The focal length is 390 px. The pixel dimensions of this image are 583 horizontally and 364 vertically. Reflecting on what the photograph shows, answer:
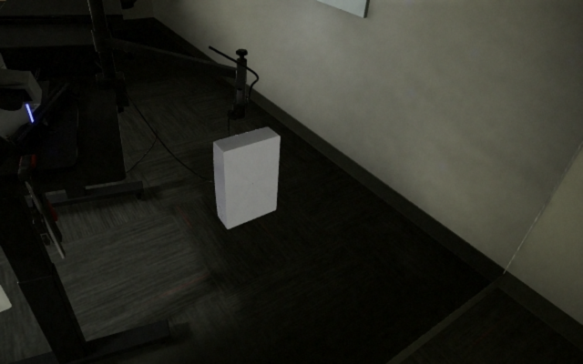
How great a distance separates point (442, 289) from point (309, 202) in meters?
0.79

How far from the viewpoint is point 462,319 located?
1597mm

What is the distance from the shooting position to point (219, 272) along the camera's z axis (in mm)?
1698

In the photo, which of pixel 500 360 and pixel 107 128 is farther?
pixel 500 360

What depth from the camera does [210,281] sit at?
5.432 feet

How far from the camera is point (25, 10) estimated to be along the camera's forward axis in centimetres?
118.0

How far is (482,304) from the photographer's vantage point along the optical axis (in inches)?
65.64

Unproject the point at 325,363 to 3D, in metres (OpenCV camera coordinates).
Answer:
(0.123, 0.653, 1.404)

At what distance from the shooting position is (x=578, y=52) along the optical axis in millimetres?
1251

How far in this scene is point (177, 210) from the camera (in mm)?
1997

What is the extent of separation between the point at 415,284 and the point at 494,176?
565 millimetres

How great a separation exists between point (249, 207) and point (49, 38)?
37.48 inches

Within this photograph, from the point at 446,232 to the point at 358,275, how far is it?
51.2 cm

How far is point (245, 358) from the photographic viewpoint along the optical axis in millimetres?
1398

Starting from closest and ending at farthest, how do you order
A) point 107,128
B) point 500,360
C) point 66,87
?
point 107,128 → point 66,87 → point 500,360

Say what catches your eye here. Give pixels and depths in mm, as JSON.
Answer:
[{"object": "white rectangular box", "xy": [238, 157], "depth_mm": 439}]

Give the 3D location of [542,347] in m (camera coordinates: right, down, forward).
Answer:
(0.978, 0.644, 1.524)

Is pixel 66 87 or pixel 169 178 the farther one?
pixel 169 178
